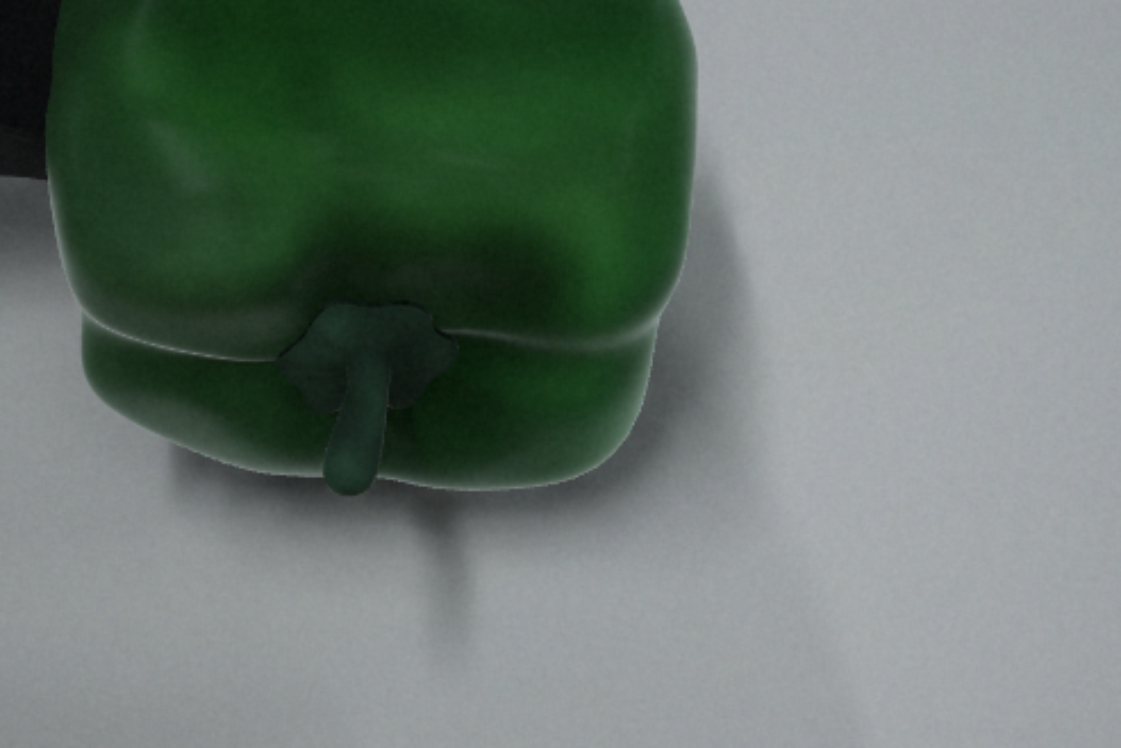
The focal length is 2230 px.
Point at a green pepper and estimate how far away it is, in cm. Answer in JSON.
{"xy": [412, 187], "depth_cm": 21.6}
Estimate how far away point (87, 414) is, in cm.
27.7
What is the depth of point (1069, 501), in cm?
27.9
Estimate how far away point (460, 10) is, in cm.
23.2
